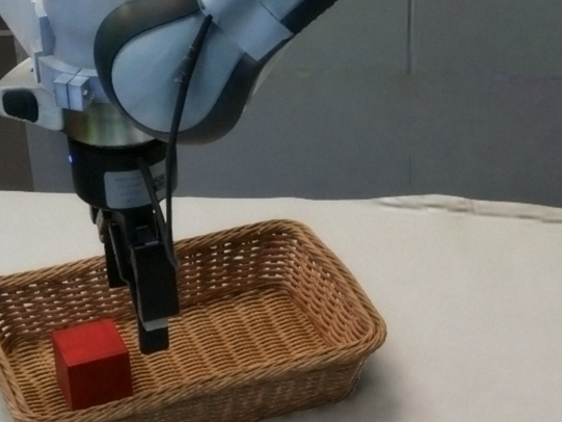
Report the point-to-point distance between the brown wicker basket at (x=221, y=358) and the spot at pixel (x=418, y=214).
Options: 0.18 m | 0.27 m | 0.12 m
0.27 m
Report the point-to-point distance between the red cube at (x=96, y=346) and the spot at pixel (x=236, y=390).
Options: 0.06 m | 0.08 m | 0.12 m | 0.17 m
0.12 m
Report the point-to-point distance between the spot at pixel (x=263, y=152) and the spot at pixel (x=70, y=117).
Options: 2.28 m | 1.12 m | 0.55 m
1.12 m
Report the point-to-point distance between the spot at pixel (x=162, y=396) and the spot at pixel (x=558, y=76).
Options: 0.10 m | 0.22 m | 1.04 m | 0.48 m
1.04 m
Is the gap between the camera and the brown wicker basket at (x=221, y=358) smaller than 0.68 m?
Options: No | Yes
No
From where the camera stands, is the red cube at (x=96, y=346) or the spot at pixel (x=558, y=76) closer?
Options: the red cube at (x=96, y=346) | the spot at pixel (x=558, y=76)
the red cube at (x=96, y=346)
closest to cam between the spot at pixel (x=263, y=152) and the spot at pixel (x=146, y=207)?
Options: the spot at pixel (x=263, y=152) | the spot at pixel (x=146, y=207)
the spot at pixel (x=146, y=207)
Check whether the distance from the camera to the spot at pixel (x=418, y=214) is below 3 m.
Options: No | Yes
Yes
